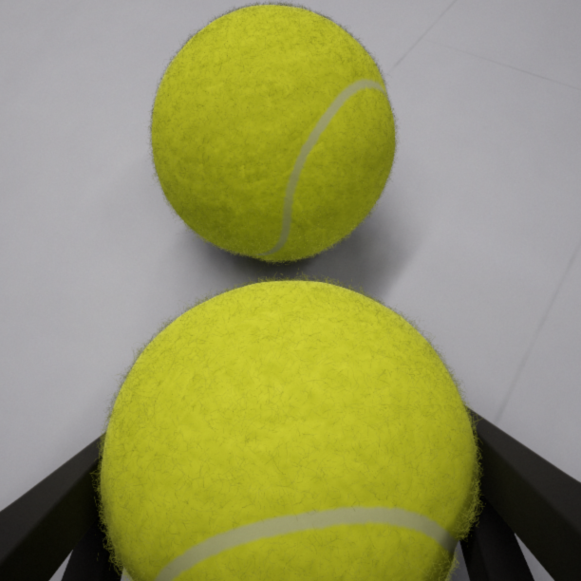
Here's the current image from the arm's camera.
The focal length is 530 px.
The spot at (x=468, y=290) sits 0.157 m from the camera.
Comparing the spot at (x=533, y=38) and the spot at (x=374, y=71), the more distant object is the spot at (x=533, y=38).
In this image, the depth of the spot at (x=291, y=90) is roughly 0.114 m.
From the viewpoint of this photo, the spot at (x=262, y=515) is 0.067 m away.
